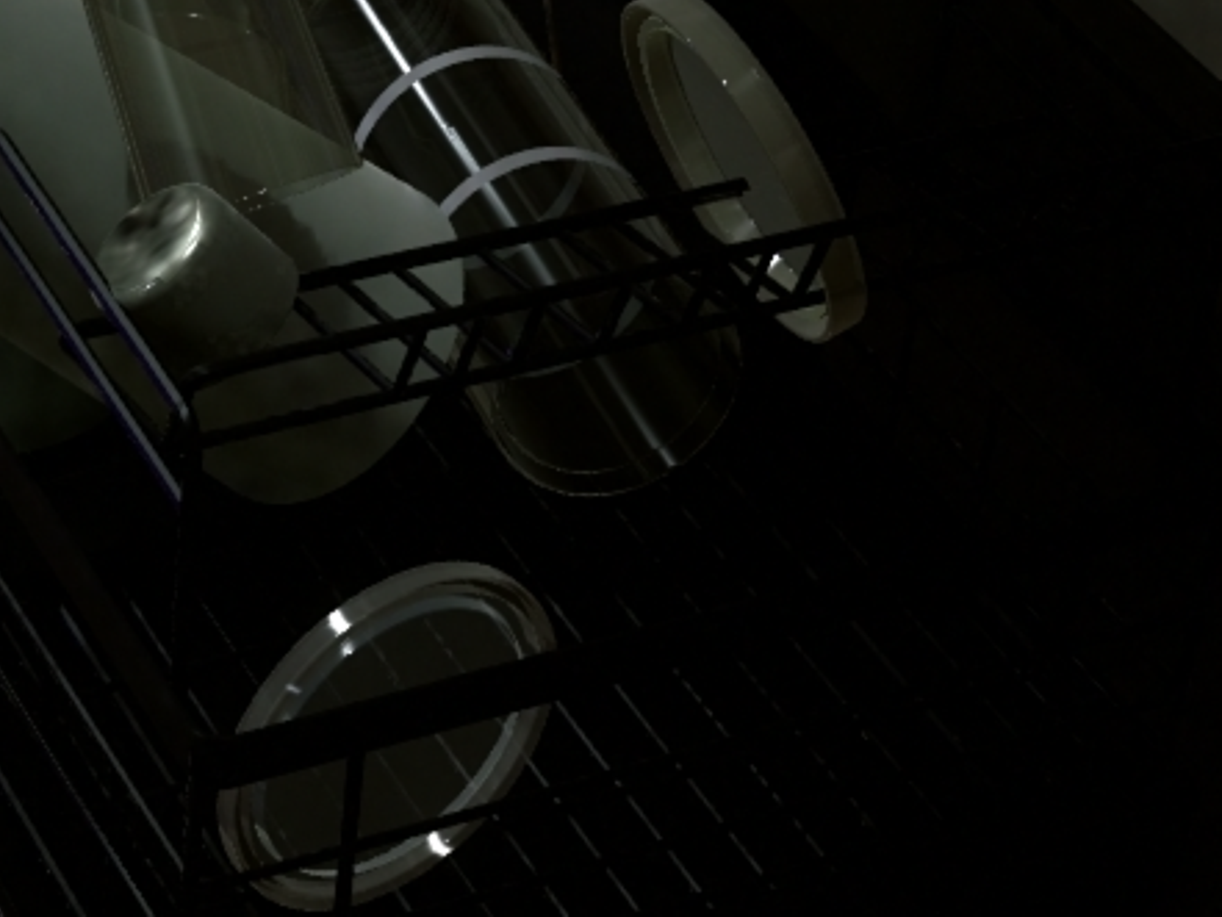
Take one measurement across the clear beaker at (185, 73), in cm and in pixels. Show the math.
Actual span ≈ 4.6 cm
Opposite edges: (111, 101), (310, 29)
Span in pixels = √((310 - 111)² + (101 - 29)²) = 212 px
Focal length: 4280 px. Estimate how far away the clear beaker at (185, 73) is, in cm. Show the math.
Depth = focal length · actual span / span in pixels = 4280 · 4.6 / 212 = 92.9 cm
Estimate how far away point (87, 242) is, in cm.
98.7
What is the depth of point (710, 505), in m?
1.14
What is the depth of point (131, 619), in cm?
108.9
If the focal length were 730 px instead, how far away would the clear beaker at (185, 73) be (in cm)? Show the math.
Depth = focal length · actual span / span in pixels = 730 · 4.6 / 212 = 15.8 cm
